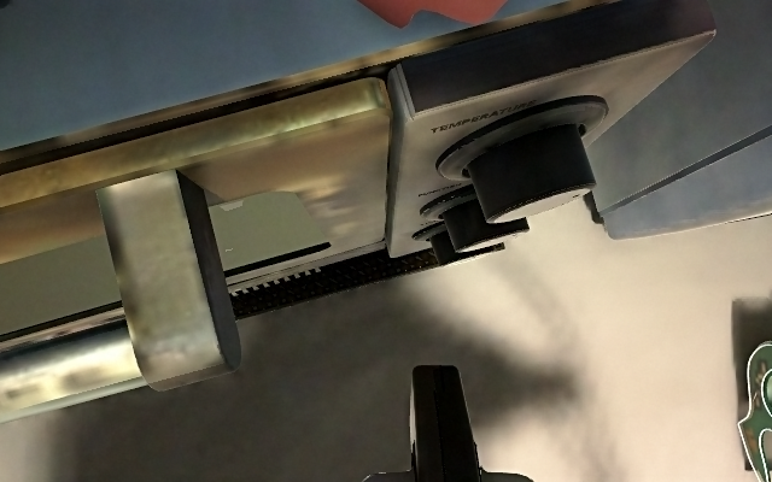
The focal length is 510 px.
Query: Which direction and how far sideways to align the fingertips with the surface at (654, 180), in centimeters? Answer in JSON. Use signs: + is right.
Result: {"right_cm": 12.2}
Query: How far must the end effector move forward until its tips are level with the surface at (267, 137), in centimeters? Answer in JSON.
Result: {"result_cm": 0.7}
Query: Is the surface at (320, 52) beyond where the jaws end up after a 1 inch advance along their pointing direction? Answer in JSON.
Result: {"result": false}
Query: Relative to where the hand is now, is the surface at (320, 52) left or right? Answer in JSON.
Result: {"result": "left"}
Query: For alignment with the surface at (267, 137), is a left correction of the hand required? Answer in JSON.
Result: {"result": true}
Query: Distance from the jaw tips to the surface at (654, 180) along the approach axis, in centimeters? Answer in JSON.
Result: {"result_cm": 14.6}
